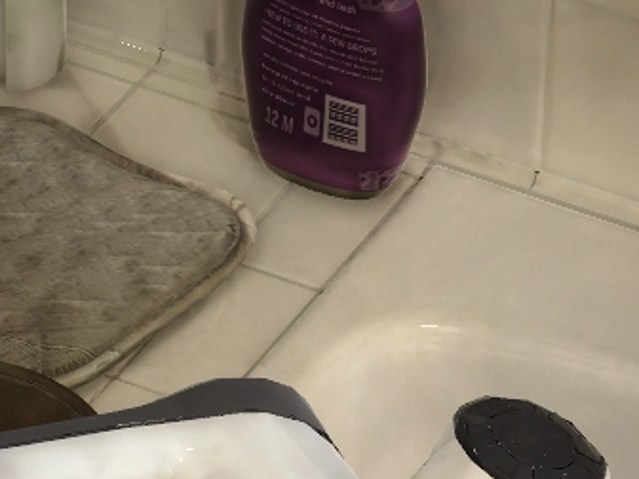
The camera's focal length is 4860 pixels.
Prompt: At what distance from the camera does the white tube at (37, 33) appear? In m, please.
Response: 2.55 m.

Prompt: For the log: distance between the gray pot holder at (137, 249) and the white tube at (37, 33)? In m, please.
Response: 0.16 m.

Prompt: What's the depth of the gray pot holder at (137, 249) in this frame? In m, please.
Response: 2.45 m.

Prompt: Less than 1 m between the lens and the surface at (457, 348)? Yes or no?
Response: No.

